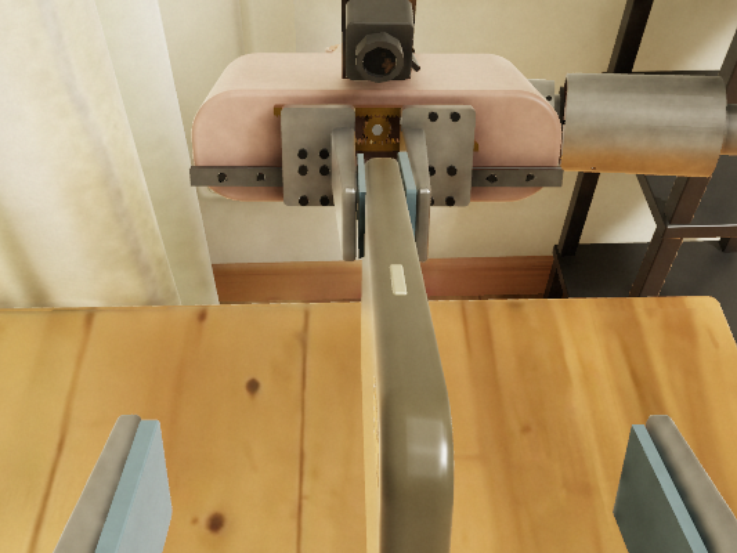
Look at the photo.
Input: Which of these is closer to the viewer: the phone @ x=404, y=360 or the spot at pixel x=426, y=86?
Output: the phone @ x=404, y=360
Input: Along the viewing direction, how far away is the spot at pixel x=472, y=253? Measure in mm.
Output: 1262 mm
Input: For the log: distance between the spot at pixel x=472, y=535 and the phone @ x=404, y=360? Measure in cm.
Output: 36 cm
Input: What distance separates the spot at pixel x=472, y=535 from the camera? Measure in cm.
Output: 47 cm
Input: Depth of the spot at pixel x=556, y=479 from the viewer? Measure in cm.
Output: 49 cm
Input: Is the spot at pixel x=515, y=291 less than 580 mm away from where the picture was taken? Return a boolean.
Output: false
